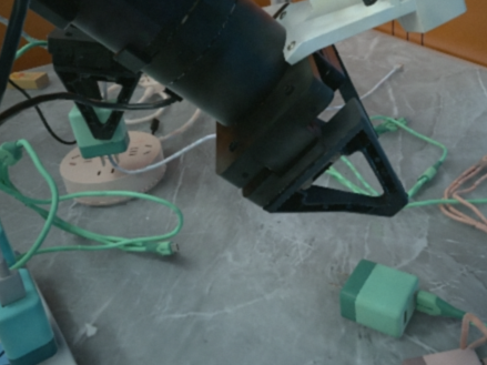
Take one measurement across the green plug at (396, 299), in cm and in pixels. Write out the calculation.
Real span: about 4.4 cm
Opposite edges: (383, 333), (407, 273)
Span in the image = sqrt((407 - 383)^2 + (333 - 273)^2) = 65 px
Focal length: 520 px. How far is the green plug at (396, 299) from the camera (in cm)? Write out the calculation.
Distance from the camera = focal length * real span / span in the image = 520 * 4.4 / 65 = 35.2 cm
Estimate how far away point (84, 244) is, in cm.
46.5
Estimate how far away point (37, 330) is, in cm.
31.2
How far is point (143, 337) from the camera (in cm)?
37.1
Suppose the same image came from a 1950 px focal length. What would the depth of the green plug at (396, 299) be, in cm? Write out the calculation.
Distance from the camera = focal length * real span / span in the image = 1950 * 4.4 / 65 = 132.0 cm
